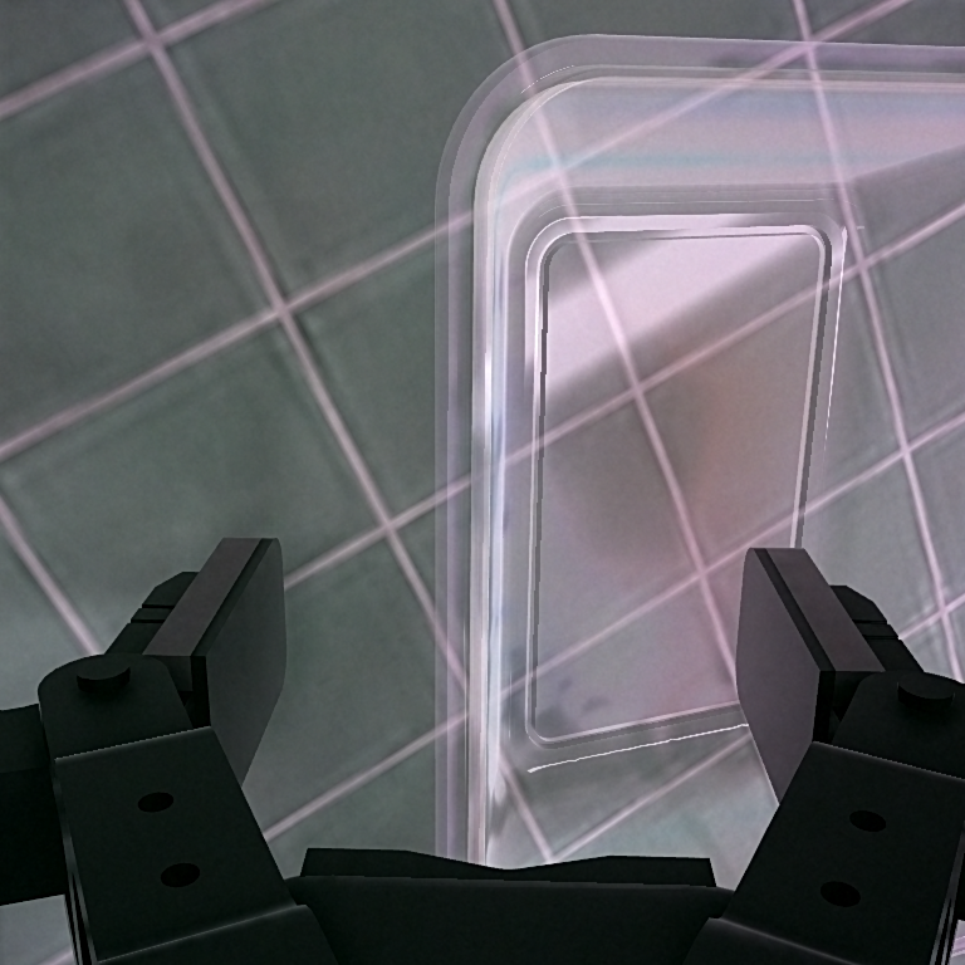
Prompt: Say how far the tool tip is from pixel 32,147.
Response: 87 mm.

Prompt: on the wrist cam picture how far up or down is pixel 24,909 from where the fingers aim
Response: Down by 56 mm.

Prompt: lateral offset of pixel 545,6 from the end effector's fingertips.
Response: Right by 4 mm.

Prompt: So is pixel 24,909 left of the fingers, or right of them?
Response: Left.

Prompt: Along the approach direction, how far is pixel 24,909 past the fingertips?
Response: 8 mm.

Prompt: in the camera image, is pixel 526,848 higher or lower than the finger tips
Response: Lower.

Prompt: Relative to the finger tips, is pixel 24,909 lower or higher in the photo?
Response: Lower.

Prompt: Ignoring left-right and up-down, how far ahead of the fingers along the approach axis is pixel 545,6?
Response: 42 mm.

